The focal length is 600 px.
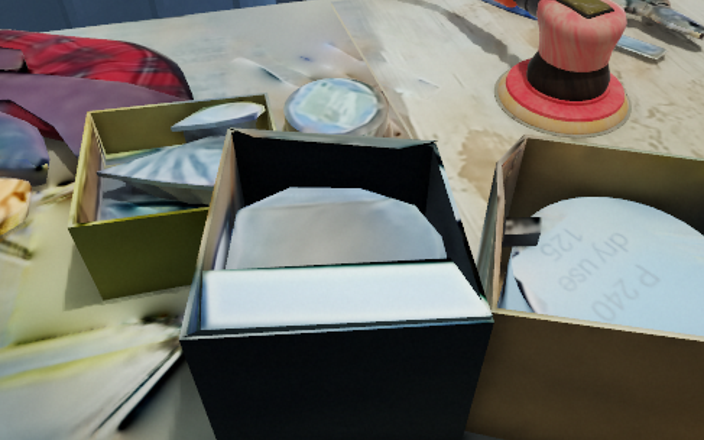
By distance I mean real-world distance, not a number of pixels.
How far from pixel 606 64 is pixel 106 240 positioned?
0.424 metres

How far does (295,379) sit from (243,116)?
0.237 m

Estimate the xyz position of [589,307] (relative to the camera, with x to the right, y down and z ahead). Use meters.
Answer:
(0.117, 0.043, 0.296)

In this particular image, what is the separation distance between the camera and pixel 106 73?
55.3cm

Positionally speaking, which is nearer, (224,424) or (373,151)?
(224,424)

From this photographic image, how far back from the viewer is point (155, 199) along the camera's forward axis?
44.2 centimetres

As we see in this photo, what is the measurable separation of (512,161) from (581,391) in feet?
0.418

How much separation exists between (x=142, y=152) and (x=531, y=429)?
34.8cm

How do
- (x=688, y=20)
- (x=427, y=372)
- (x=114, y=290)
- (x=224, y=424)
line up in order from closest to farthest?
(x=427, y=372) < (x=224, y=424) < (x=114, y=290) < (x=688, y=20)

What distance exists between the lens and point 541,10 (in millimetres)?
514

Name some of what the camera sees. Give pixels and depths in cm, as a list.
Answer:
- blue scraper [630, 45]: 61.7 cm
- folded striped sheet [152, 175]: 42.3 cm
- red orbital sander [561, 75]: 51.8 cm

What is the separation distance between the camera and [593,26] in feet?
1.583

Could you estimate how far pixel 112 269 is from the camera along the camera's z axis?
0.390 m

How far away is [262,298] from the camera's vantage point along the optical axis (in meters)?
0.258

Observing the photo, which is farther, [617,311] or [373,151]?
[373,151]

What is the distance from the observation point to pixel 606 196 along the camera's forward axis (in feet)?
1.166

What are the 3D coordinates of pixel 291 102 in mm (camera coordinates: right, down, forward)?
(-45, -88, 449)

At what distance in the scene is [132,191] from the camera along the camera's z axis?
44.8cm
